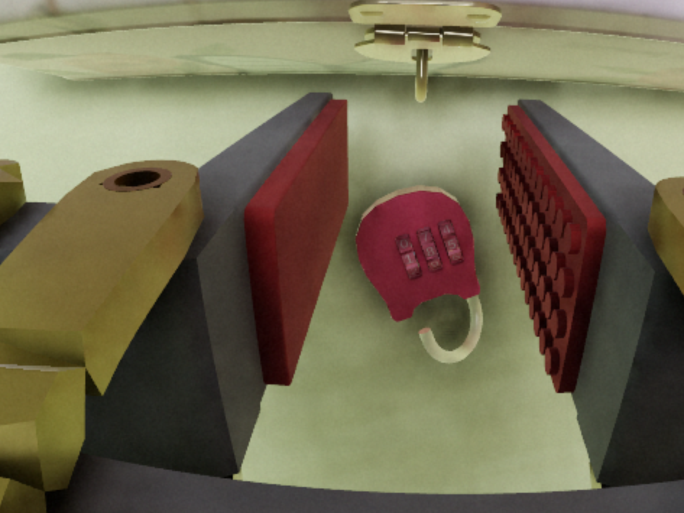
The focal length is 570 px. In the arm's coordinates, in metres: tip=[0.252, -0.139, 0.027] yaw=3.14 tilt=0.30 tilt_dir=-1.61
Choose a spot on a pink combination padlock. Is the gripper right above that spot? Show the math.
Pink combination padlock: pixel (418, 229)
Where the gripper would land: (419, 159)
Gap right in the picture ≈ 0.000 m
Gap up in the picture ≈ -0.018 m
Picture right, in the arm's axes = (cos(yaw), sin(yaw)) = (cos(3.14), sin(3.14)) = (-1.000, 0.002)
Picture up, in the arm's axes = (-sin(yaw), cos(yaw)) = (-0.002, -1.000)
Move = gap right × picture right + gap up × picture up = 0.000 × (-1.000, 0.002) + (-0.018) × (-0.002, -1.000) = (0.000, 0.018) m
Target = tip + move = (0.252, -0.139) + (0.000, 0.018) = (0.252, -0.121) m
Length of the move = √(0.000² + 0.018²) = 0.018 m
Lined up (within 0.02 m)? 0.018 < 0.02, so yes
